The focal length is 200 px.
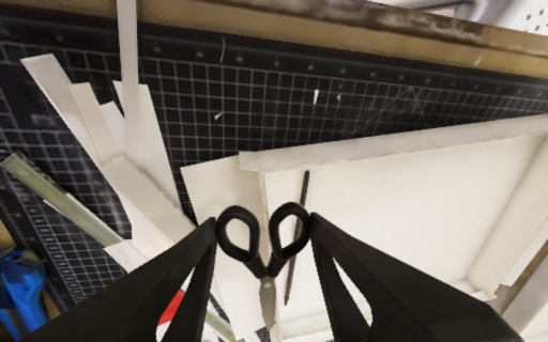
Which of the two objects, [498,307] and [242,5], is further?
[498,307]

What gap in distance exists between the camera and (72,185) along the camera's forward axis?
0.151m

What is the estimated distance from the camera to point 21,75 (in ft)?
0.387

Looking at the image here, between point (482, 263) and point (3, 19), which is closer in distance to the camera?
point (3, 19)

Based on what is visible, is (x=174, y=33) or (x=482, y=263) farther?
(x=482, y=263)

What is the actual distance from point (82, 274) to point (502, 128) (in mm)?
404

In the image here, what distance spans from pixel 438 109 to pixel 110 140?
0.267 metres

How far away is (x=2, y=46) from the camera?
0.111 metres

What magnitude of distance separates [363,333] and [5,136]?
236 millimetres

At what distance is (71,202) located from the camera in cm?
15.3

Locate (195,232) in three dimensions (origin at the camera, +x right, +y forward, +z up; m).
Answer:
(-0.034, 0.086, -0.027)

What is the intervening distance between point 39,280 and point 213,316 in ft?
0.573

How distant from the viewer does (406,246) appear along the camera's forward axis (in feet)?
0.829

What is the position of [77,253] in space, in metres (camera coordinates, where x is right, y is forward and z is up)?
(-0.178, 0.179, -0.075)

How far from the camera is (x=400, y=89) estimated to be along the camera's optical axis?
161mm

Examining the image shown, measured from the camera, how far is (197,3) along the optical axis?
0.120 meters

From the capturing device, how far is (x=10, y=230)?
0.521 feet
